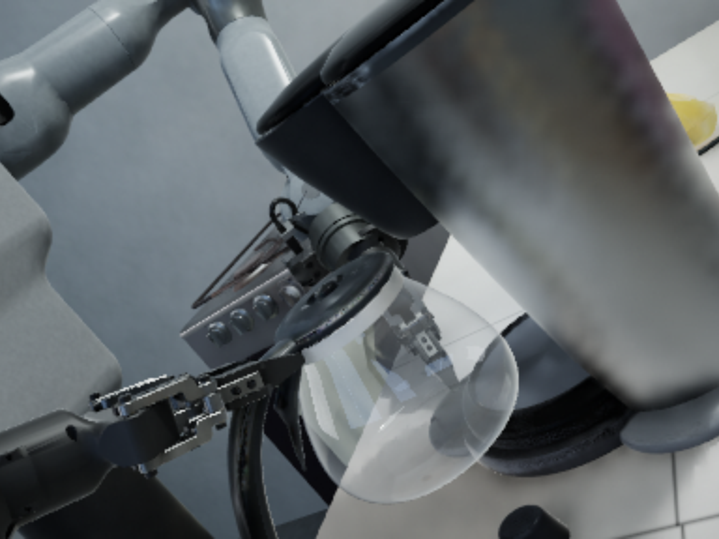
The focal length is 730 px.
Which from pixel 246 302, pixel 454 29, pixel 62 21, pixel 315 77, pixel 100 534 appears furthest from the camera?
pixel 62 21

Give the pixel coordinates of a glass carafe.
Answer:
(369, 399)

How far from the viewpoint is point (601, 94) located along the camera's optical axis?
37.9 centimetres

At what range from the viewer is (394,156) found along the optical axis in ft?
1.315

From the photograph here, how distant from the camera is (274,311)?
136.9cm

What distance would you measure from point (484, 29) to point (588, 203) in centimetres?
10.5

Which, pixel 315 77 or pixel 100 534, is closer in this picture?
pixel 315 77

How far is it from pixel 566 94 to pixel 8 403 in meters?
0.549

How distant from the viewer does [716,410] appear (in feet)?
1.382

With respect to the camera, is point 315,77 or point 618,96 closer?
point 618,96

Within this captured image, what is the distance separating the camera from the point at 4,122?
80.8 cm

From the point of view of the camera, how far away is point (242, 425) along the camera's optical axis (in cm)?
43.3

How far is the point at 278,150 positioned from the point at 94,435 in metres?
0.203

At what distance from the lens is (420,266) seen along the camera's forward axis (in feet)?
4.367

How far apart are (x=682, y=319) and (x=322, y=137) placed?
23.0cm

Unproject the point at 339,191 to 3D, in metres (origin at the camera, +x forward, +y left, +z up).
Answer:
(0.476, 0.013, 0.050)

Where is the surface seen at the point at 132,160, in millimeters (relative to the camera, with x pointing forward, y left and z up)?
(1982, 619, 298)

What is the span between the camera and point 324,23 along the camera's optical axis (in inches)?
64.26
